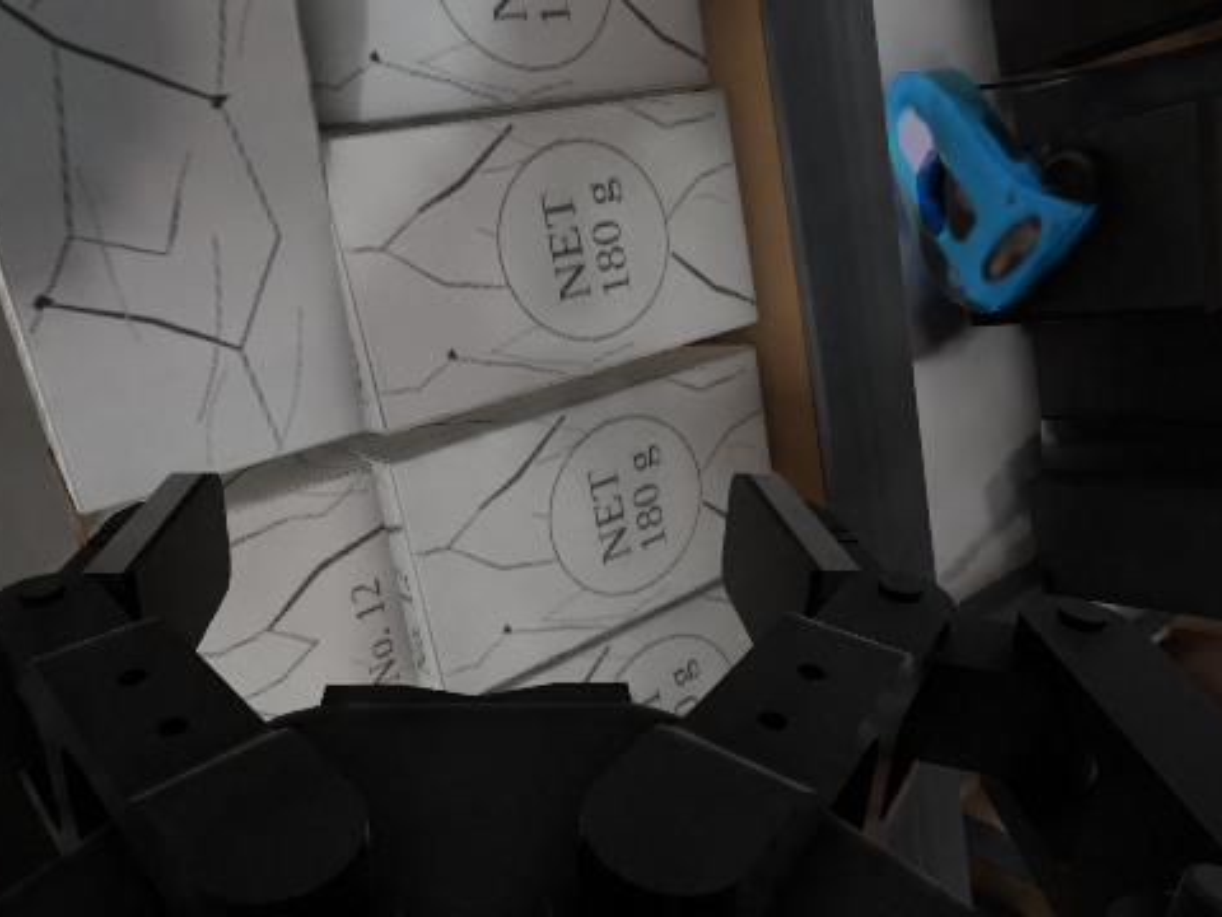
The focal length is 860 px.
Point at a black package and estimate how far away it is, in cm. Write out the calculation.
Position in the image: (1195, 207)
Opposite edges: (1112, 122), (1124, 318)
Size in pixels = √((1124 - 1112)² + (318 - 122)²) = 196 px
Actual size ≈ 18.5 cm
Depth = focal length × actual size / size in pixels = 860 × 18.5 / 196 = 81.2 cm
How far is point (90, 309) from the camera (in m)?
0.196
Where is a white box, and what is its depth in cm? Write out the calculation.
Position in the image: (637, 220)
Opposite edges: (521, 115), (561, 381)
Size in pixels = √((561 - 521)² + (381 - 115)²) = 269 px
Actual size ≈ 7.6 cm
Depth = focal length × actual size / size in pixels = 860 × 7.6 / 269 = 24.3 cm
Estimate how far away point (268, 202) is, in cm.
21.0
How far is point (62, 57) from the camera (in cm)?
17.9
